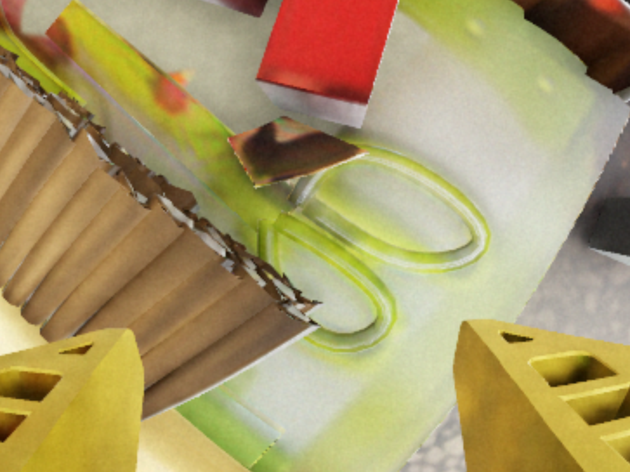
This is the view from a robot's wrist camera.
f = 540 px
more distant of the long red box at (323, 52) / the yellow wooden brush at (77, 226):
The yellow wooden brush
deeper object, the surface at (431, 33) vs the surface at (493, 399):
The surface at (431, 33)
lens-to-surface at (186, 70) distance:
18cm
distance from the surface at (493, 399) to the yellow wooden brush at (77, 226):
12cm
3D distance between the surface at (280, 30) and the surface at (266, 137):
4cm
